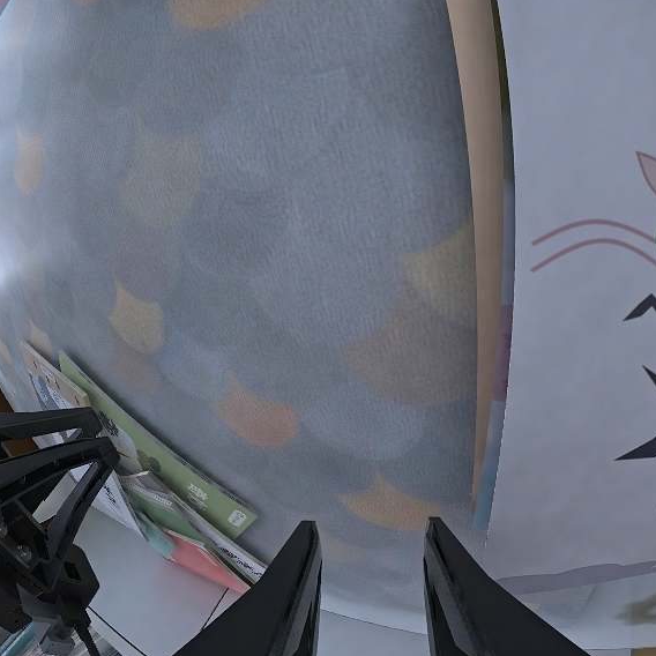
Specify the displacement of the fingertips to the pinkish red book @ x=203, y=563, resolved along the gripper's left-right, up-down and forward-back axes. Measure in inches. Just the number. Count right and up and forward as positive.
[-7.7, -11.0, +7.2]

Please report the distance between the lens and the white orange book @ x=56, y=382. Measure in inches. Just the number.
11.3

How far past the fingertips, in the pointing direction, is the green book @ x=163, y=517? Measure in inches. Just the number.
7.0

What is the lateral distance, with direction, from the gripper tips to the white orange book @ x=56, y=382? Measure in inches. Just the number. Positive means right.
-11.9

How far must the arm move sideways so the gripper is aligned with the green book @ x=163, y=517? Measure in inches. Just the number. Count right as positive.
-8.7

Relative to my fingertips, how far to the side is the spot at x=416, y=432? Measure in inches. Just the number. Positive means right.
+0.8

Which is closer to the end-of-arm tool, the spot at x=121, y=299 or the spot at x=340, y=28?
spot at x=340, y=28

